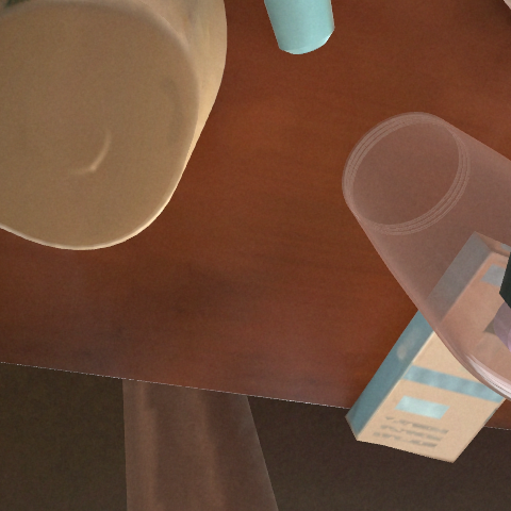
Still short of the surface at x=134, y=81 after the jaws advance 15 centimetres straight ahead?
No.
Along the gripper's forward direction, how far do the fingertips have left to the surface at x=51, y=65? Round it. Write numbers in words.
Seven centimetres.
Estimate the left/right move needed to align the gripper with the surface at x=134, y=81. Round it. Write numbers in words.
Left two centimetres.
What's the left-right separation from the fingertips to the surface at x=51, y=65? Round it. Write numbers in words.
Left four centimetres.
